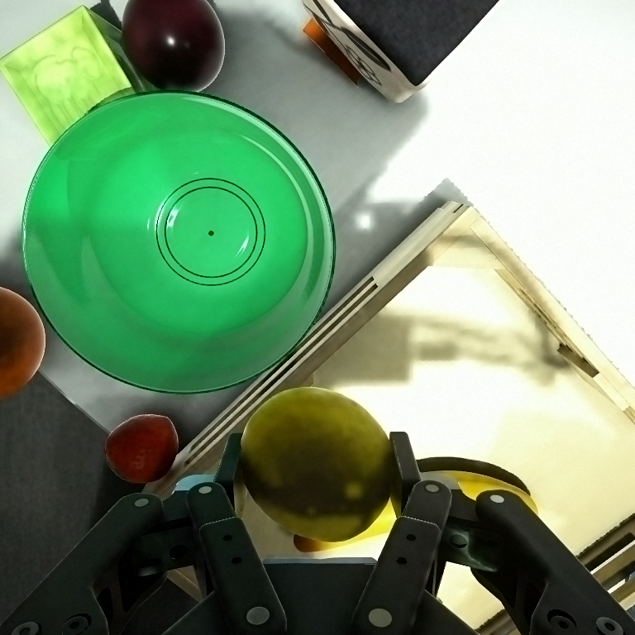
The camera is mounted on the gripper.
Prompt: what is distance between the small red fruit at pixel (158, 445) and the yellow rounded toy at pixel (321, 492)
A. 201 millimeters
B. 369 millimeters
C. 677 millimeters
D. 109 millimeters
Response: A

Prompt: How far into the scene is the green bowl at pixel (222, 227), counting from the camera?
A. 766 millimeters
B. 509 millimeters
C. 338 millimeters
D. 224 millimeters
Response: C

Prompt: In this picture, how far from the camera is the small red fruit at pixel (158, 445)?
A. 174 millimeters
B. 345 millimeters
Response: B

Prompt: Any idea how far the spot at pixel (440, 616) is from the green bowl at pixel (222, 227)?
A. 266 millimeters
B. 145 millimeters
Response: A

